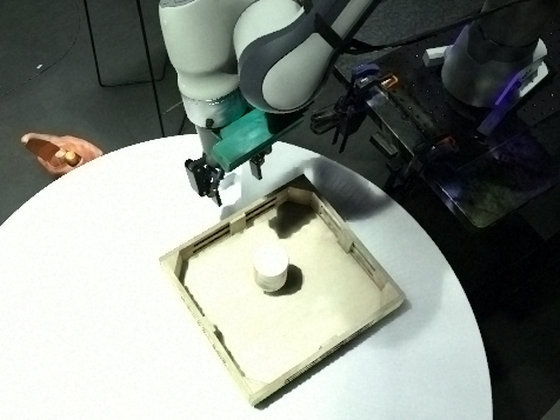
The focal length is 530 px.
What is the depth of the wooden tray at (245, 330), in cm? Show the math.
Physical size ≈ 30.1 cm
Opposite edges: (203, 333), (354, 233)
Size in pixels = √((354 − 203)² + (333 − 233)²) = 181 px
Depth = focal length × physical size / size in pixels = 530 × 30.1 / 181 = 88.1 cm
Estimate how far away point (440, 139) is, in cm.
103.9
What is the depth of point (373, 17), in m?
1.220
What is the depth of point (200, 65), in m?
0.647
